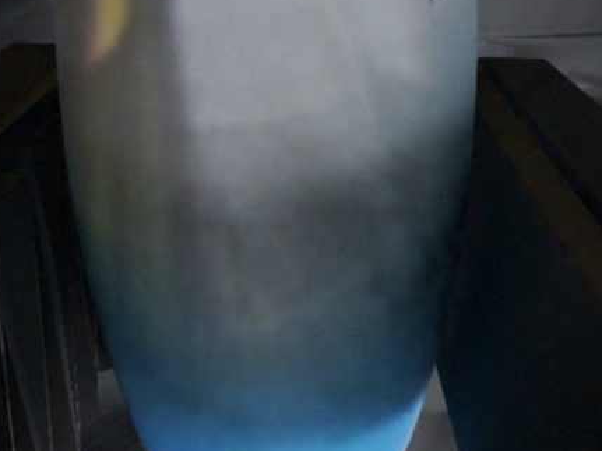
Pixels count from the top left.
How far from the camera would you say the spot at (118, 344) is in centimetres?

~6 centimeters

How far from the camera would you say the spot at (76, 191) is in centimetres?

~5 centimeters

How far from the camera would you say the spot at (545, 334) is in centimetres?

~5 centimeters

